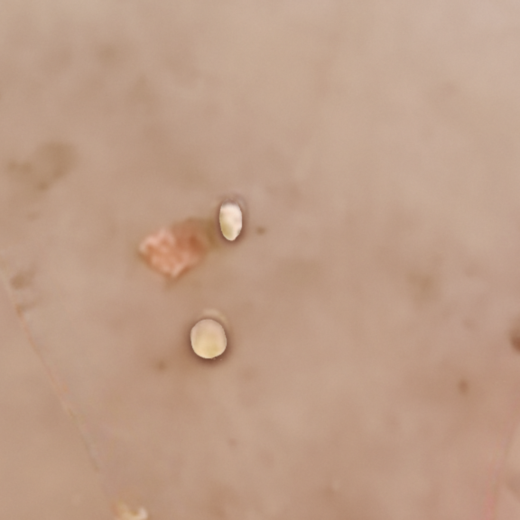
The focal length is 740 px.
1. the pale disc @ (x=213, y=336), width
1.3 inches
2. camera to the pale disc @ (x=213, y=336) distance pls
28.2 inches
